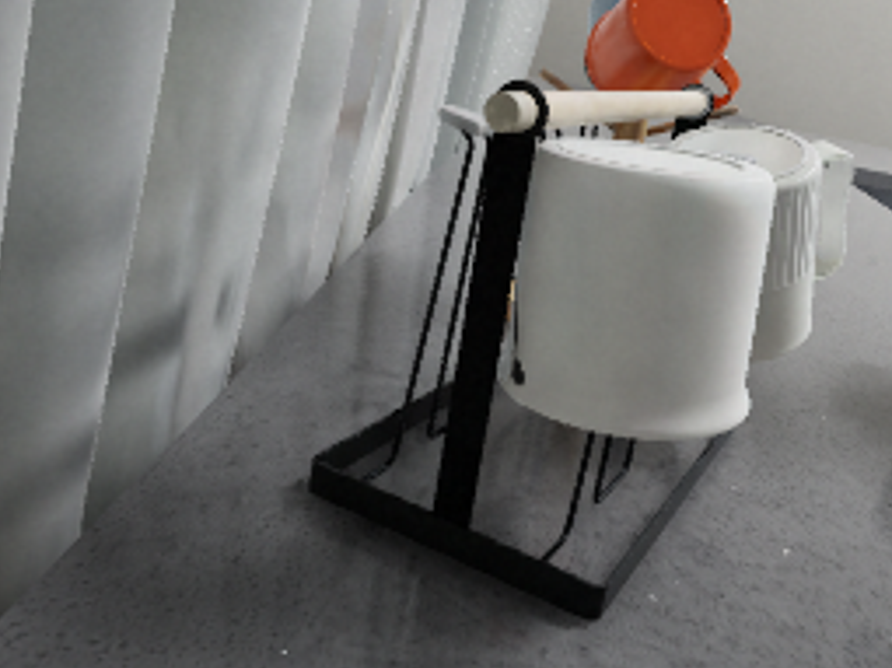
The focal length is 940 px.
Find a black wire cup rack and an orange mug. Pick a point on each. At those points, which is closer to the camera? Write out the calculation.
Black wire cup rack: at (449, 526), depth ≈ 35.5 cm
Orange mug: at (648, 36), depth ≈ 52.4 cm
Compare the depths: 35.5 < 52.4
Closer: black wire cup rack
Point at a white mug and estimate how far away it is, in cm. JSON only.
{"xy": [613, 351], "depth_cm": 30.5}
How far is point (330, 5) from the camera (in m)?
0.519
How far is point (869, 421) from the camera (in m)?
0.578
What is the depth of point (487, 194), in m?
0.329
